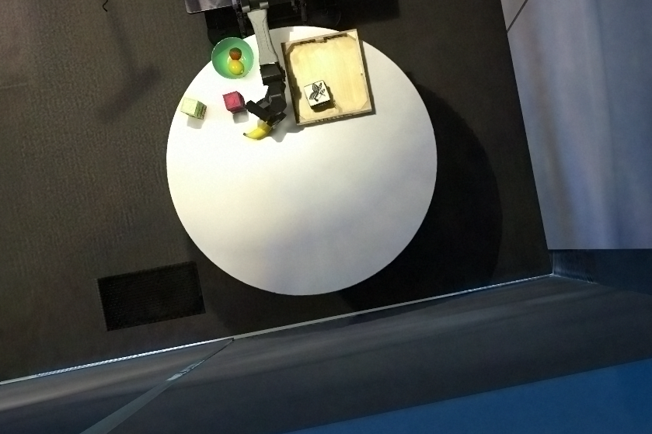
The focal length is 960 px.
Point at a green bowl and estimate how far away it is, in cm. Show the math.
Pixel: (228, 43)
Opposite edges: (218, 43), (247, 73)
Apparent size = sqrt((247 - 218)^2 + (73 - 43)^2) = 42 px
Real size ≈ 14.8 cm
Depth = focal length * real size / apparent size = 960 * 14.8 / 42 = 338.3 cm
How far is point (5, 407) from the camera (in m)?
3.206
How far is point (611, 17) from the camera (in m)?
2.632
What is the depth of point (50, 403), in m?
3.031
